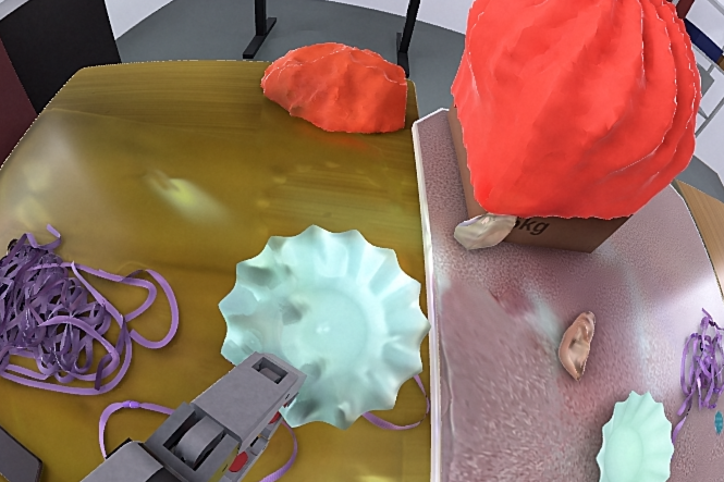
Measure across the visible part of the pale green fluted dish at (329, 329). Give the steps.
Real size ≈ 18.1 cm
Edge pixels: (261, 252), (396, 396)
Apparent size = √((396 − 261)² + (396 − 252)²) = 197 px
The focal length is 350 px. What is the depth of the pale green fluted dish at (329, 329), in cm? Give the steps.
Distance = focal length × real size / apparent size = 350 × 18.1 / 197 = 32.2 cm
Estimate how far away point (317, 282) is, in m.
0.355
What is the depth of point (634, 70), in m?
0.221
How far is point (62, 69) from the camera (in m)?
1.003
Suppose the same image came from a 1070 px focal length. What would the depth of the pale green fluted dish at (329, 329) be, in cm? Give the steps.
Distance = focal length × real size / apparent size = 1070 × 18.1 / 197 = 98.3 cm
